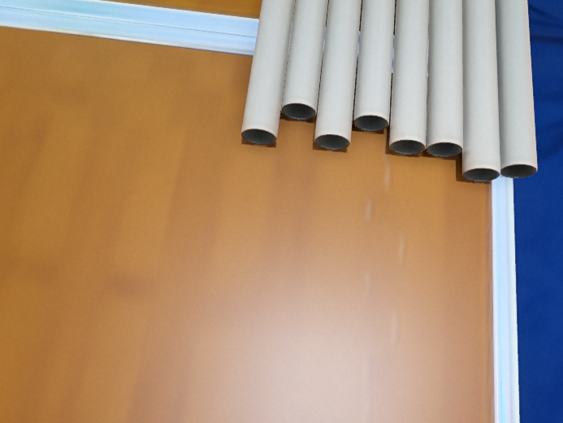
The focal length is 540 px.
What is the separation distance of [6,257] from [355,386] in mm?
152

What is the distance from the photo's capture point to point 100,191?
241 millimetres

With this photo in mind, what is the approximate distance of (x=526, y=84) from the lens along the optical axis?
9.43 inches

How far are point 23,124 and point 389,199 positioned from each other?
169 mm

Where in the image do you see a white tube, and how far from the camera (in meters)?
(378, 105), 0.236 meters

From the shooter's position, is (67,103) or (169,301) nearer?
(169,301)

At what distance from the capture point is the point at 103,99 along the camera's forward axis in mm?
256

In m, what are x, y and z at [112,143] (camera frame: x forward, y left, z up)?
(0.249, 0.076, 0.031)

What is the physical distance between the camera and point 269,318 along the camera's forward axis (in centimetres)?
22.4

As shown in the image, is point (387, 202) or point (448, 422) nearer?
point (448, 422)

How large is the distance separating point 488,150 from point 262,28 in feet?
0.379

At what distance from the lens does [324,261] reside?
0.758 feet

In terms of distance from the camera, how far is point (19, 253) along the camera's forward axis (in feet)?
0.764

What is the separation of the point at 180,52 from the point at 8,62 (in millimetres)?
81

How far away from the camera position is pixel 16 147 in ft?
0.814

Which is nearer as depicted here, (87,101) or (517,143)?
(517,143)

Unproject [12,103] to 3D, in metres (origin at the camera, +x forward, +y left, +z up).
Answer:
(0.255, 0.123, 0.050)

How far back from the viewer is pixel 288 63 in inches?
9.74
